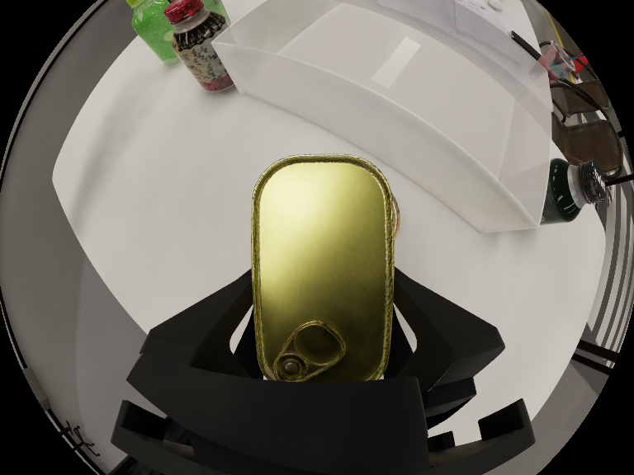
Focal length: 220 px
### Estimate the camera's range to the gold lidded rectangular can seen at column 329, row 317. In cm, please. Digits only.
8.5

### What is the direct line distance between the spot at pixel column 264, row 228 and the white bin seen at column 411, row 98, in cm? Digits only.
24.0

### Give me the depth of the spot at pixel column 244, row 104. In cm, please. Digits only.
22.0

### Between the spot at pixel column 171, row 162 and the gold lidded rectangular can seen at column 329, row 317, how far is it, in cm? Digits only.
26.0

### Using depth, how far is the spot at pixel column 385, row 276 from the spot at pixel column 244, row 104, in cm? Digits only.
24.6

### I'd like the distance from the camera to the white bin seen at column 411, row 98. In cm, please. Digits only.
21.0

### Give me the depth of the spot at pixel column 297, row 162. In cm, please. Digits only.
8.7

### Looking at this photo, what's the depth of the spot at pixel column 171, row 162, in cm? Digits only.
22.1

